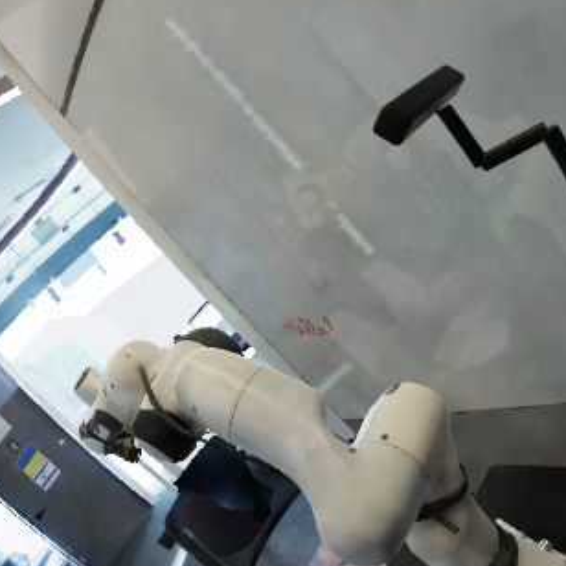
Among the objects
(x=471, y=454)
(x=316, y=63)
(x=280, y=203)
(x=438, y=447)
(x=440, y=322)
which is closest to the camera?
(x=438, y=447)

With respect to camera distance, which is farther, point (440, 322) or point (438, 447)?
point (440, 322)

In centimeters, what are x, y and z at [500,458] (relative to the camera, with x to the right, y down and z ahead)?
(53.8, 42.7, 107.9)

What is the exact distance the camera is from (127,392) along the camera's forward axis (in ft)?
2.38

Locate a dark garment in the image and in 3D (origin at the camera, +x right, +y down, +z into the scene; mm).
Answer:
(219, 478), at (-181, 511, 1236)

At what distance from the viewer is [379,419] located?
563 millimetres

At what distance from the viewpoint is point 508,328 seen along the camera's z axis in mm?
815

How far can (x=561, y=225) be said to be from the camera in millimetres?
628

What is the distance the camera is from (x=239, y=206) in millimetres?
1063

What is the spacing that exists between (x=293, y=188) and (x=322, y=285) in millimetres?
244

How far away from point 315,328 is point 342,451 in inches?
26.97

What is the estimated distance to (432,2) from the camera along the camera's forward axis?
21.60 inches

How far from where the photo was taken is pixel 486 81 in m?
0.57

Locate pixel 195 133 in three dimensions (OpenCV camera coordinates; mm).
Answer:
(-185, -312, 989)

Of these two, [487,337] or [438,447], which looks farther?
[487,337]

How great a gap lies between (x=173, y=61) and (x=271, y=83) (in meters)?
0.23

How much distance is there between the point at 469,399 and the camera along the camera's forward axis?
1.01m

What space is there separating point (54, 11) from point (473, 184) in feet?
3.31
